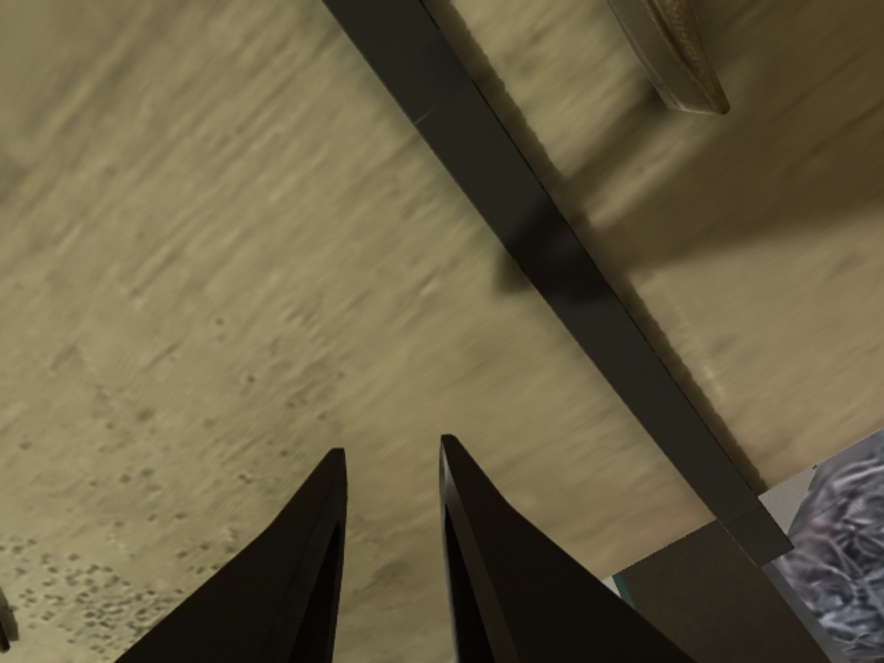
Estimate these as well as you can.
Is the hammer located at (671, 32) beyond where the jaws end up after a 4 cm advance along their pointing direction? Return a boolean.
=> false
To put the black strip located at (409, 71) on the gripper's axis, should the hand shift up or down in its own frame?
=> up
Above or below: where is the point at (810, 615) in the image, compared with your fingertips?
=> below
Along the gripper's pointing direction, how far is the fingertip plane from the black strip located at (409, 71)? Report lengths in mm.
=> 40 mm
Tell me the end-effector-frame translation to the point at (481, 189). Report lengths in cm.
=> 2.4 cm to the right, 5.2 cm up, 3.9 cm forward
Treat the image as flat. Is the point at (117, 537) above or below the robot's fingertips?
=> below
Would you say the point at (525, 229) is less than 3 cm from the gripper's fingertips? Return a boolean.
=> false
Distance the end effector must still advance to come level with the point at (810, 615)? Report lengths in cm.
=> 9.8 cm
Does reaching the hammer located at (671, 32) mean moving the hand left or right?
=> right
